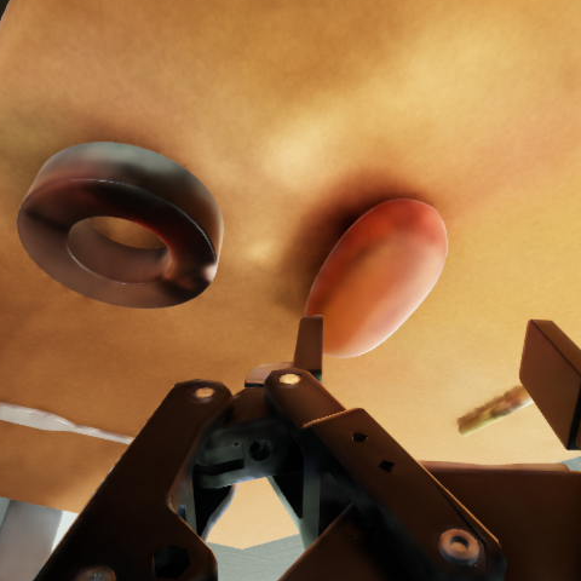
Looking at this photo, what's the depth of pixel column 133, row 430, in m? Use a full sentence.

The camera is separated from pixel column 133, row 430 by 0.357 m.

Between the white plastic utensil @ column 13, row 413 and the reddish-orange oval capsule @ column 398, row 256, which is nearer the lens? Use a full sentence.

Between the reddish-orange oval capsule @ column 398, row 256 and the white plastic utensil @ column 13, row 413, the lens is nearest to the reddish-orange oval capsule.

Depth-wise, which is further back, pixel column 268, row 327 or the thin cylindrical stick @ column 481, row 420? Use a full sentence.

Of pixel column 268, row 327 and the thin cylindrical stick @ column 481, row 420, the one farther from the camera is the thin cylindrical stick @ column 481, row 420.

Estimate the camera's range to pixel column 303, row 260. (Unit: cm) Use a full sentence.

Pixel column 303, row 260 lies at roughly 21.5 cm from the camera.

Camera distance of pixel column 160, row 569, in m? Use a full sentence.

Along the camera's viewing axis, pixel column 160, row 569 is 0.077 m out.

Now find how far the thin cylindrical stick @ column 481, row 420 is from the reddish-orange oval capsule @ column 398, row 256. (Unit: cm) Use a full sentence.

Between the reddish-orange oval capsule @ column 398, row 256 and the thin cylindrical stick @ column 481, row 420, the distance is 17.3 cm.

